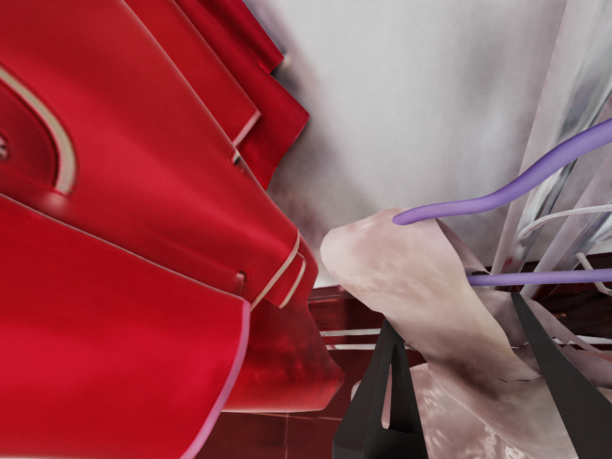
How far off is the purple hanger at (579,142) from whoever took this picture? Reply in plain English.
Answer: From the viewpoint of this photo, the purple hanger at (579,142) is 64 mm away.
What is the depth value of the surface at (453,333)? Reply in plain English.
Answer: In camera coordinates, the surface at (453,333) has a depth of 127 mm.
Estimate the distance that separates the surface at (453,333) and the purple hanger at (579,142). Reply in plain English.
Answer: The estimated distance from the purple hanger at (579,142) to the surface at (453,333) is 96 mm.
